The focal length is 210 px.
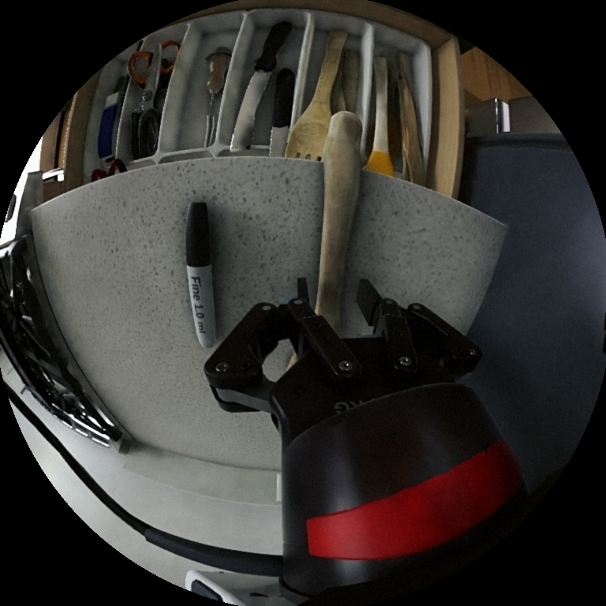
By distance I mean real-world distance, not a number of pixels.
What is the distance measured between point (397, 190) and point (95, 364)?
50.0 cm

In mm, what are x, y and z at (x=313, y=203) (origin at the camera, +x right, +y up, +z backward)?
(8, 78, -155)

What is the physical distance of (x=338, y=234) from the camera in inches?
6.09

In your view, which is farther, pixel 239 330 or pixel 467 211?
pixel 467 211

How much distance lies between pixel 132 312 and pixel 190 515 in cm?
52.3

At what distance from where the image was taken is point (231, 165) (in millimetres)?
136

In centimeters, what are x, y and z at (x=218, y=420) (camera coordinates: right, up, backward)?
(-13.9, -19.6, -29.8)

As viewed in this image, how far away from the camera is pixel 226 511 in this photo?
12.54 inches

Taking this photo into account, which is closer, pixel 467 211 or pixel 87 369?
pixel 467 211

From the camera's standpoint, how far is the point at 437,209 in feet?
0.513

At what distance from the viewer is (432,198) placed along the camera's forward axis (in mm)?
151

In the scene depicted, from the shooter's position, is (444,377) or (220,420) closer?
(444,377)

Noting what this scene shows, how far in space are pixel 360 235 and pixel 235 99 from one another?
0.280 m

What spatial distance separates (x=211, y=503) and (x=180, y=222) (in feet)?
2.000

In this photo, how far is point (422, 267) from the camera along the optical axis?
0.184 m

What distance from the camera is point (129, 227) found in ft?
0.492

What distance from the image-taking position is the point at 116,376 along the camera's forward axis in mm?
252
